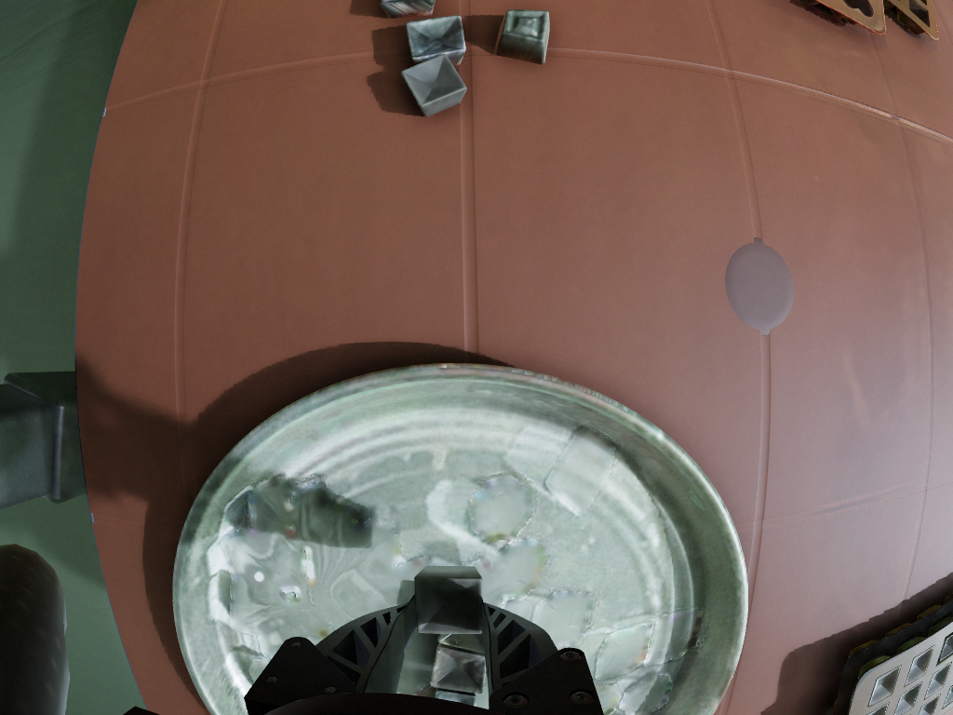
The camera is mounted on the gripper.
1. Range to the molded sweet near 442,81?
0.205 m
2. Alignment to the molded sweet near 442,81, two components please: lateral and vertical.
left: 0.006 m / up: 0.221 m
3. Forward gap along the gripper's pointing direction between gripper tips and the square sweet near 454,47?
0.034 m
